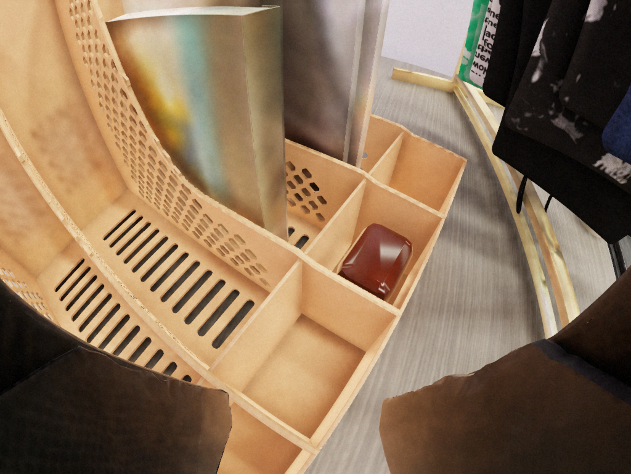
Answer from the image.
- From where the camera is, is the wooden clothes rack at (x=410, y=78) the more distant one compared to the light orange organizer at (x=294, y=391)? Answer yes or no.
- yes
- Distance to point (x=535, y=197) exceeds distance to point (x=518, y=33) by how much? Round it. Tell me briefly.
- That's about 9 cm.
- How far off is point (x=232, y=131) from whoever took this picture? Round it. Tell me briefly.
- 14 cm from the camera.
